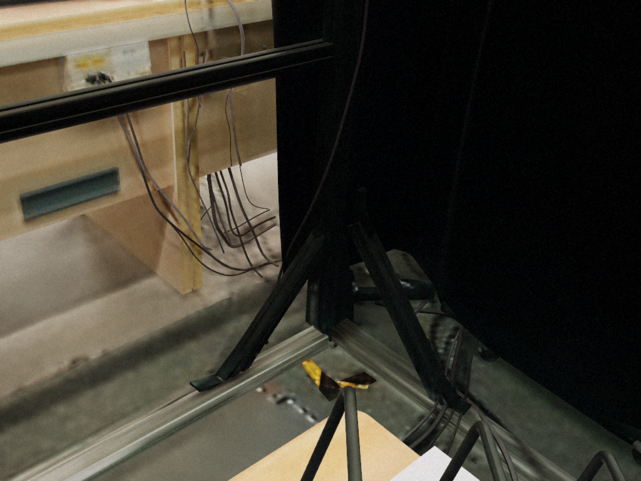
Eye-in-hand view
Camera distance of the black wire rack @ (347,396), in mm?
251 millimeters.
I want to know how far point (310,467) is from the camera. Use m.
0.275 meters.
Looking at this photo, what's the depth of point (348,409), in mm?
245 millimeters.
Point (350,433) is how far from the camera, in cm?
23.4 centimeters.
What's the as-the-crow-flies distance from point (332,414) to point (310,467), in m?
0.027 meters.
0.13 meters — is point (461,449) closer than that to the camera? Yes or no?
No.
